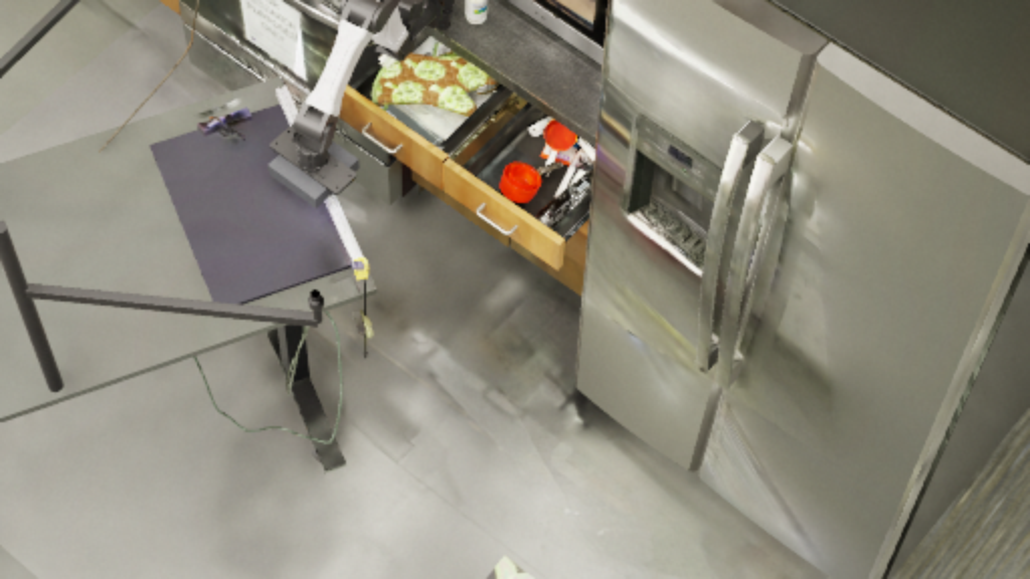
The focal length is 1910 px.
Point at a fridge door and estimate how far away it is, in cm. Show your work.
Position in the image: (827, 364)
Edges: (730, 265), (972, 371)
Apparent size = √((972 − 730)² + (371 − 265)²) = 264 px
Real size ≈ 50.7 cm
Depth = focal length × real size ÷ apparent size = 1910 × 50.7 ÷ 264 = 366.8 cm
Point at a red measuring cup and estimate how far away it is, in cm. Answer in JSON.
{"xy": [513, 196], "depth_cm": 434.8}
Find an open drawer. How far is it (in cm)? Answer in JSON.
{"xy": [467, 181], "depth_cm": 432.0}
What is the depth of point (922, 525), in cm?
453.4
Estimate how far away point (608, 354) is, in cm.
458.7
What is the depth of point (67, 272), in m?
4.09
